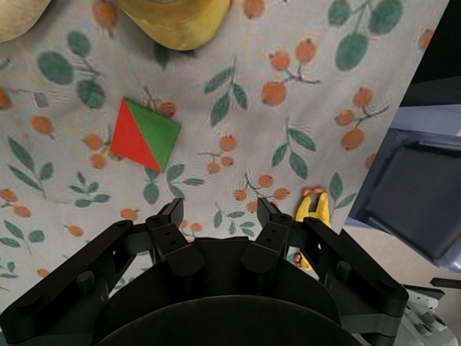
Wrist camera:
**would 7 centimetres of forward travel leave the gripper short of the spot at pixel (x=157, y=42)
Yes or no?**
No.

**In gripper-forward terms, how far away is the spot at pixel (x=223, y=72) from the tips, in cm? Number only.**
4.7

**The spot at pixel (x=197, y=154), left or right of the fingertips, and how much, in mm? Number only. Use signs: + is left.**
30

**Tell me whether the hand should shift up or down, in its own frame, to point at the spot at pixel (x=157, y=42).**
up

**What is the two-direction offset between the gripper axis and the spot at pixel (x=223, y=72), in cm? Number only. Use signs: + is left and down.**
[-0.5, -13.9]

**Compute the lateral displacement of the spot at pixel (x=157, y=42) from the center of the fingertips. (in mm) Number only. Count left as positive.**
63

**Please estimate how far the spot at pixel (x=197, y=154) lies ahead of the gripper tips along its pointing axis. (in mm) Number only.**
63

